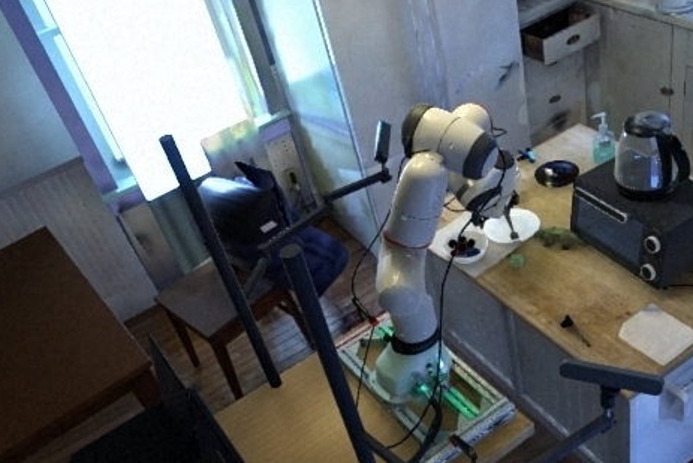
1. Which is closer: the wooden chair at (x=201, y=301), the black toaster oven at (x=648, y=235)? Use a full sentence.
Comparing how far the wooden chair at (x=201, y=301) and the black toaster oven at (x=648, y=235) are from the camera, the nearer is the black toaster oven.
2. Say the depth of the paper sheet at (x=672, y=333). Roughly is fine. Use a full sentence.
From where the picture was taken, the paper sheet at (x=672, y=333) is about 6 feet away.
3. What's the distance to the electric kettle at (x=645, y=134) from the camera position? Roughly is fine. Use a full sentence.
Looking through the camera, the electric kettle at (x=645, y=134) is about 6 feet away.
